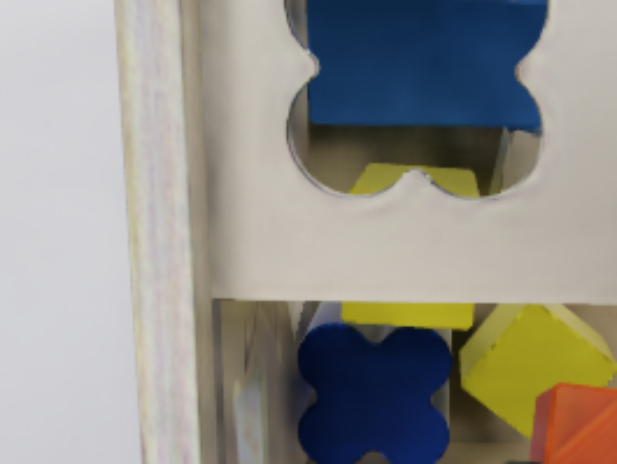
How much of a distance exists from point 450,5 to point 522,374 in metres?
0.089

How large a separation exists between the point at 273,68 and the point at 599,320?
0.489ft

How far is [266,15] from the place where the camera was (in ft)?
0.498

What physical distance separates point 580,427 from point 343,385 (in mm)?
90

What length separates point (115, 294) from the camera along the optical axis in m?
0.301

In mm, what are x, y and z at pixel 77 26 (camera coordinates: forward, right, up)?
(289, -61, 55)

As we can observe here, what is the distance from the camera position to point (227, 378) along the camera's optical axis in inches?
6.71

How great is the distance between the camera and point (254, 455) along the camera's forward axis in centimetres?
20.5

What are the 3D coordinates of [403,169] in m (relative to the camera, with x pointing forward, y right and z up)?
(0.257, 0.025, 0.016)

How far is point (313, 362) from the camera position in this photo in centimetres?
23.8

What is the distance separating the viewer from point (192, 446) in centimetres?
15.2

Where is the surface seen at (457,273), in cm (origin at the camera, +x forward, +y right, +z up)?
(15.4, 2.3, -0.6)

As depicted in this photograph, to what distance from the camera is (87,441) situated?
0.310 meters

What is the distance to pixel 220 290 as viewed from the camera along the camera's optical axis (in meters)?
0.160

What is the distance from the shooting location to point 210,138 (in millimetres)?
156
